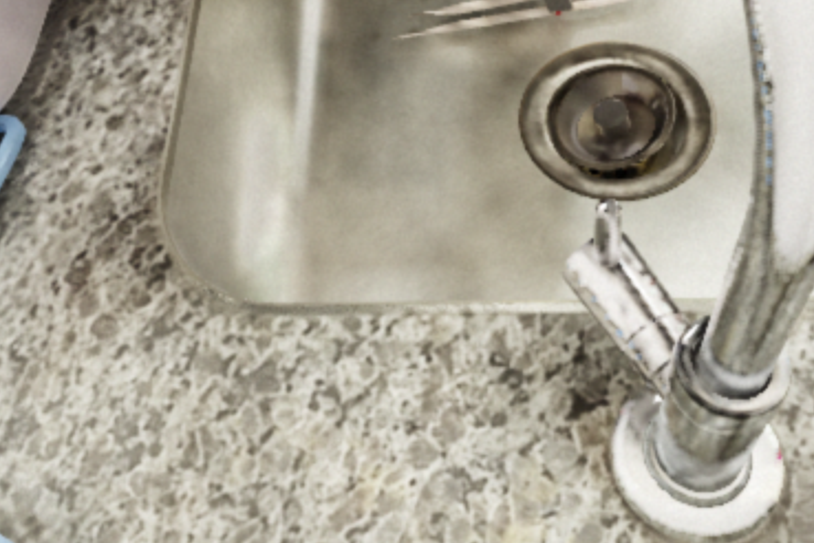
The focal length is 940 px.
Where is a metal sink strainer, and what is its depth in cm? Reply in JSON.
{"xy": [596, 129], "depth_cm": 50.8}
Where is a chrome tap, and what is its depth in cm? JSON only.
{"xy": [729, 488], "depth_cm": 27.2}
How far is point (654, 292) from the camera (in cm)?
26.0
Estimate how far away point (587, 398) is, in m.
0.303
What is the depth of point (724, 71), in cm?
49.6
